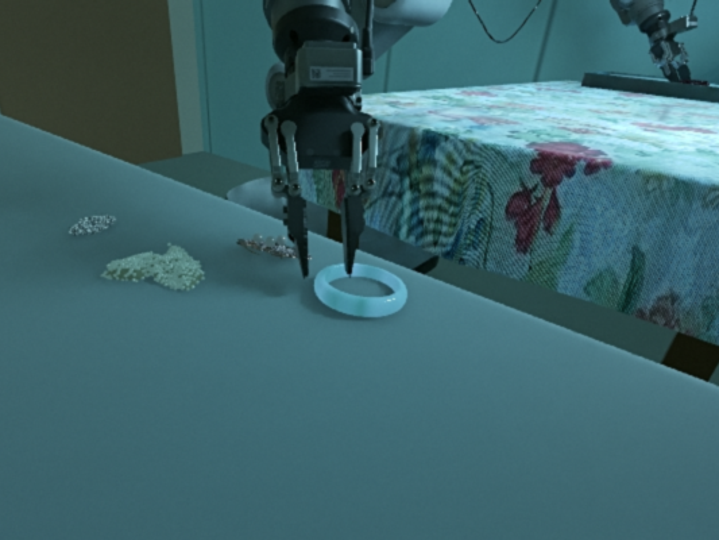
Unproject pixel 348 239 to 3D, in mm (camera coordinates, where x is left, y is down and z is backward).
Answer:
(8, -23, -332)

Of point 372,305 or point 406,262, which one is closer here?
point 372,305

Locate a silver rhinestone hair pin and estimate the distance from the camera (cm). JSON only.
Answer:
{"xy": [97, 224], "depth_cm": 40.4}

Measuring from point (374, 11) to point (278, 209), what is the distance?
0.54m

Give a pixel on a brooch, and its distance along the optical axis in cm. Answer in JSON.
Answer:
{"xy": [258, 239], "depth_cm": 39.0}

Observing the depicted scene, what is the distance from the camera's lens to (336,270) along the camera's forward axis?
0.36 meters

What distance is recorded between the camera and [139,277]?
33.5 centimetres

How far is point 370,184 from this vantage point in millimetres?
337

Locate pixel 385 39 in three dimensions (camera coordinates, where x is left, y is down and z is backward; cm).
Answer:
(-6.4, -57.8, -113.0)

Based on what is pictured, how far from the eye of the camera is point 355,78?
0.948 ft

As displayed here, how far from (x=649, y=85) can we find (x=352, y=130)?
3.799 feet

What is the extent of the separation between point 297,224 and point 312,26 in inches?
5.87

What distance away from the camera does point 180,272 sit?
328 millimetres

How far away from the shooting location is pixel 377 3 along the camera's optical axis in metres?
1.02

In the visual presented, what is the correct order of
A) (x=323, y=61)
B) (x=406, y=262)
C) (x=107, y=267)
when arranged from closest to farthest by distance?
(x=323, y=61) < (x=107, y=267) < (x=406, y=262)

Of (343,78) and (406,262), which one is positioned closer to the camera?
(343,78)

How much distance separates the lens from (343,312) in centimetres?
31.7

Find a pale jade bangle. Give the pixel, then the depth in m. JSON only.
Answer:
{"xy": [382, 276], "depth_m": 0.365}

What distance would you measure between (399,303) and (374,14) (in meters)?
0.94

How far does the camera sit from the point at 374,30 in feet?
3.54
